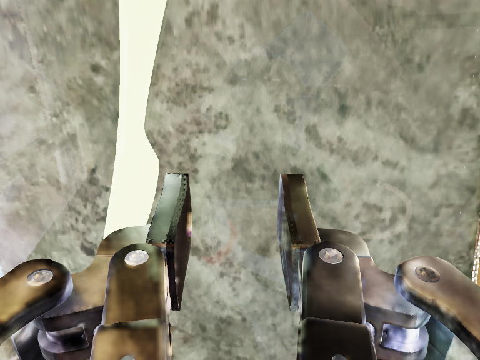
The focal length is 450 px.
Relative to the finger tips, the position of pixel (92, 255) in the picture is lower.
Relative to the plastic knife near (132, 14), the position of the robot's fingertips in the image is lower.
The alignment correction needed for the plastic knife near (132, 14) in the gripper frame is 41 millimeters left and 45 millimeters up.
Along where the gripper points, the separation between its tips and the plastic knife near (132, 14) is 65 millimeters.
